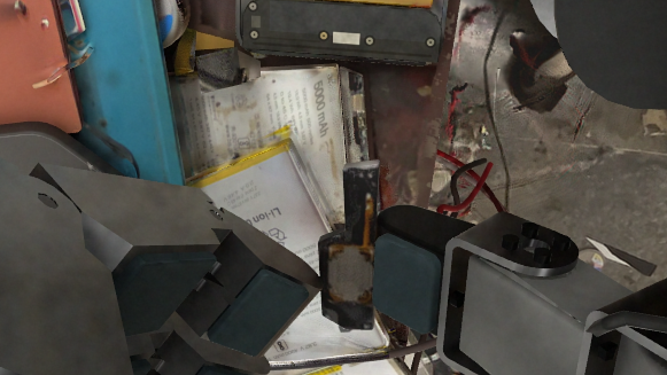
Compute the norm of the vector from the red cord at pixel (470,197) to the black speaker module at pixel (356,311).
Answer:
25.6 centimeters
nearer the camera? the point at (184,180) or the red cord at pixel (470,197)
Answer:
the point at (184,180)
Find the depth of the battery component at pixel (242,67).
Answer:
30.3 centimeters
